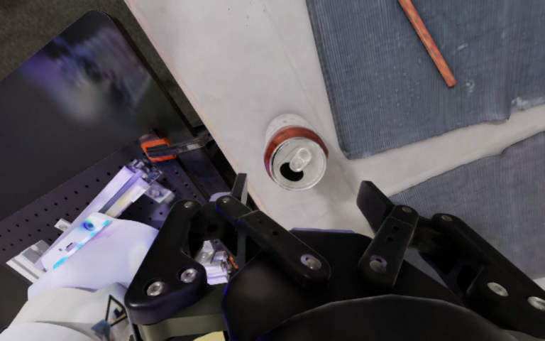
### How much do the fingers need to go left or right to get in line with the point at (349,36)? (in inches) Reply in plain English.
To line the gripper up with the point at (349,36), it needs to move 2.8 in right.

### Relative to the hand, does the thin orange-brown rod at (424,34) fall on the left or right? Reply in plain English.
Relative to the end effector, the thin orange-brown rod at (424,34) falls on the right.

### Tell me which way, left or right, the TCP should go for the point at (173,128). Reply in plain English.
With the gripper as reference, the point at (173,128) sits to the left.

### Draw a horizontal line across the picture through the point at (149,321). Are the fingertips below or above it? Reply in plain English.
The fingertips appear above the point at (149,321) in the picture.

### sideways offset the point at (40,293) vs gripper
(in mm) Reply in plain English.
The left/right gap between the gripper fingers and the point at (40,293) measures 282 mm left.

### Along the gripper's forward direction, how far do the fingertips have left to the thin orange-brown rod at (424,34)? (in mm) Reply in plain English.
To be level with the thin orange-brown rod at (424,34), the gripper must still advance 139 mm.

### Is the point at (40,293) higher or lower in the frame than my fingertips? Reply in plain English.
The point at (40,293) is lower in the frame.

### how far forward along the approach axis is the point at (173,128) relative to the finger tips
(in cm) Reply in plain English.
The approach-axis offset between the TCP and the point at (173,128) is 17.2 cm.

